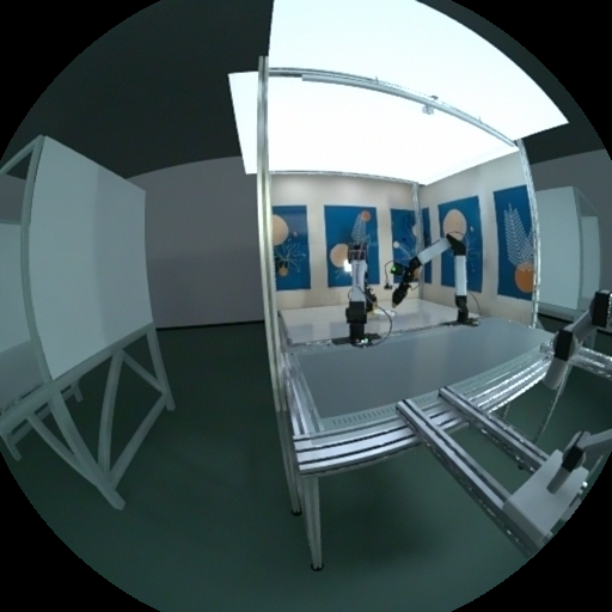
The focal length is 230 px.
Would you say the spot at pixel 483,242 lies more than 2200 mm from where the camera is? Return a boolean.
False
Would you say the spot at pixel 308,557 lies more than 280 mm from where the camera is? Return a boolean.
True
Would you say the spot at pixel 190,521 lies more than 300 mm from where the camera is? Return a boolean.
True
Would you say the spot at pixel 275,184 lies more than 800 mm from where the camera is? Return a boolean.
True
Would you say the spot at pixel 306,245 lies more than 780 mm from where the camera is? Return a boolean.
True
Would you say the spot at pixel 230,442 lies more than 3000 mm from where the camera is? Return a boolean.
False
The spot at pixel 275,184 from the spot at pixel 459,451, distance? [mm]
1702 mm.
More than 540 mm between the camera and the spot at pixel 459,451? Return a boolean.
False
